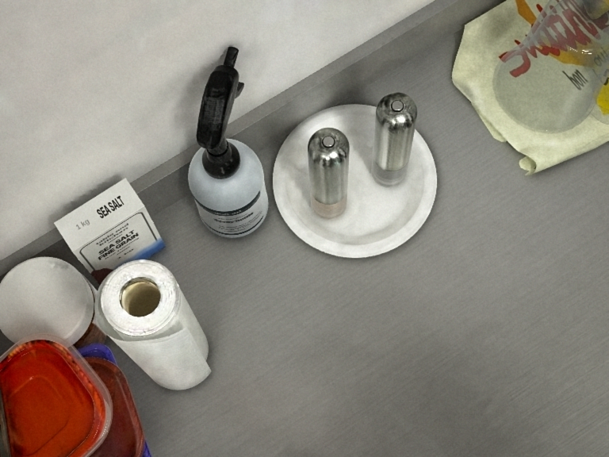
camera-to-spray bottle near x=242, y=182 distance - 1.26 metres
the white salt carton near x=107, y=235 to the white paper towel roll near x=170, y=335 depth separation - 0.16 metres
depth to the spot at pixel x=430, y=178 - 1.39 metres
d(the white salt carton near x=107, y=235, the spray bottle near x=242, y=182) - 0.18 metres
